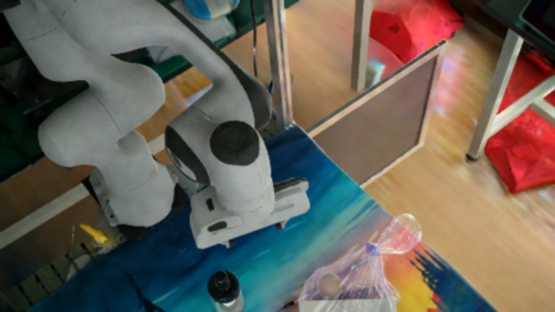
Please report the distance between the lens and the black bottle cap located at (226, 284).

It's about 129 cm away.

Depth-wise, which is further back, the point at (239, 195) or the point at (355, 124)?

I think the point at (355, 124).

Now find how far the black bottle cap located at (226, 284) is from the point at (353, 111).

Roughly 73 cm in a straight line.

Need to know the nearer one: the point at (477, 148) or the point at (254, 216).

The point at (254, 216), by the look of it.

i need the depth for the point at (399, 273)

Approximately 142 cm.

What's the depth of the point at (365, 10) in this frame?

Close to 227 cm.

